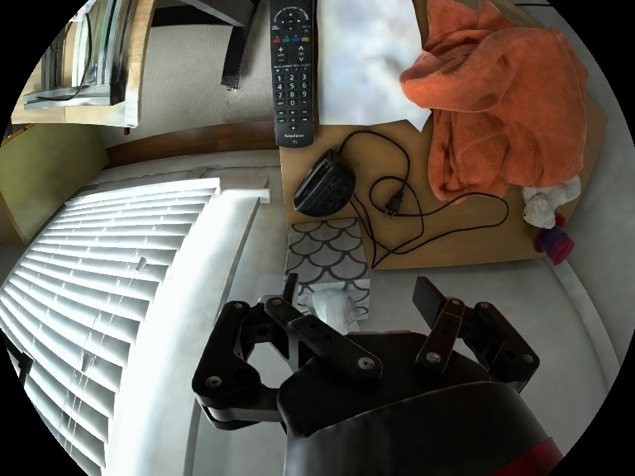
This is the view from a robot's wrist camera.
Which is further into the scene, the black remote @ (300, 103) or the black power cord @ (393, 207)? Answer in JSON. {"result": "black power cord"}
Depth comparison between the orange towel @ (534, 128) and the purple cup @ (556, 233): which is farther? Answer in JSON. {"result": "purple cup"}
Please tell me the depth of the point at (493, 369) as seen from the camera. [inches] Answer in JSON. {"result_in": 2.6}
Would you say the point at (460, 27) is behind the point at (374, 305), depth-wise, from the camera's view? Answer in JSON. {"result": false}
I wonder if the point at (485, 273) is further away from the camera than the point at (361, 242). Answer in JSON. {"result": true}
